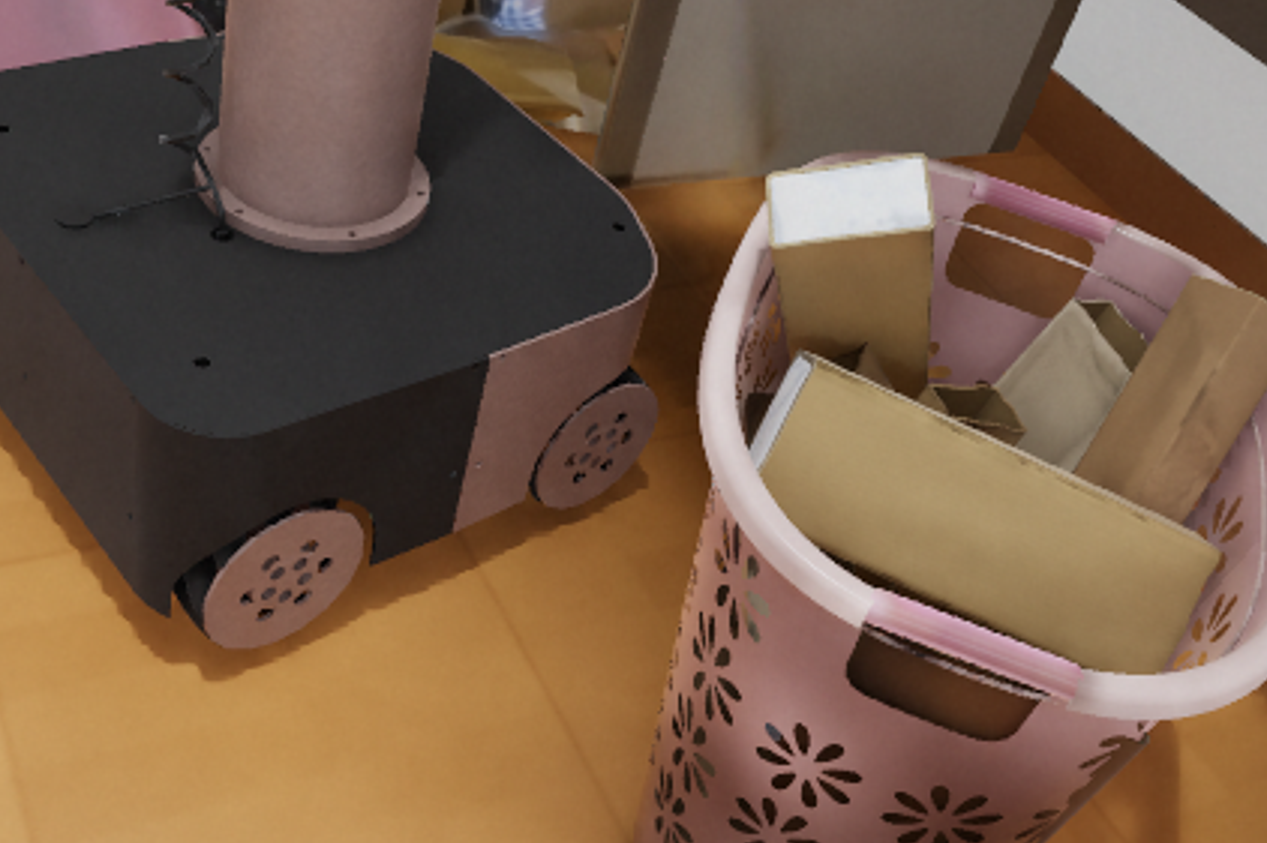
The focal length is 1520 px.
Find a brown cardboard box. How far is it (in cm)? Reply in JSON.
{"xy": [1169, 439], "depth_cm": 97.3}
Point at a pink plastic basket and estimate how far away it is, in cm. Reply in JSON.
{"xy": [803, 601], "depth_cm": 81.0}
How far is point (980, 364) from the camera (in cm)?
118.6
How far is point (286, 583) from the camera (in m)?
1.147
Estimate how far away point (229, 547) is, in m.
1.090
